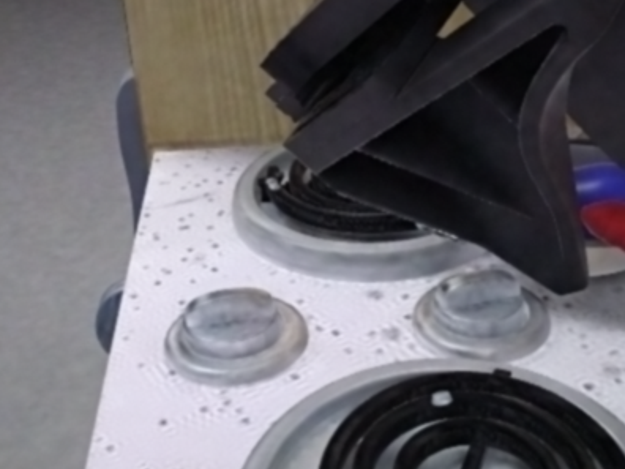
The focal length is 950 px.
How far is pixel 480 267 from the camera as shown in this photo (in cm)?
40.8

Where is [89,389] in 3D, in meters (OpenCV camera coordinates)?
(-0.294, 0.204, 1.319)

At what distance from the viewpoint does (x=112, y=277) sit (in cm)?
155.6

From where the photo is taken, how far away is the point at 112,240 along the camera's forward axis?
165.5 cm

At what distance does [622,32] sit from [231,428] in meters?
0.18

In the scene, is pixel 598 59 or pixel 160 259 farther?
pixel 160 259

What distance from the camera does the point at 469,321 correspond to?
0.35m

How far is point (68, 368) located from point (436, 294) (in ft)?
3.52

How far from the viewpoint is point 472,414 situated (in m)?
0.31

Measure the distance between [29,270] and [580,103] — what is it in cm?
142.8

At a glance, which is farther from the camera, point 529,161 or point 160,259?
point 160,259

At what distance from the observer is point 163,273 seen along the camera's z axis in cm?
41.8

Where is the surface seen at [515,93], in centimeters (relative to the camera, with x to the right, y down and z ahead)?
(3.9, -2.7, 18.1)

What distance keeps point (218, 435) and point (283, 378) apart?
35 mm

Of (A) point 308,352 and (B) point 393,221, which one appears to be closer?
(A) point 308,352

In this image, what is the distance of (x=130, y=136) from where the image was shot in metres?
0.58

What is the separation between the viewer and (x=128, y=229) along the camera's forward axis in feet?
5.53
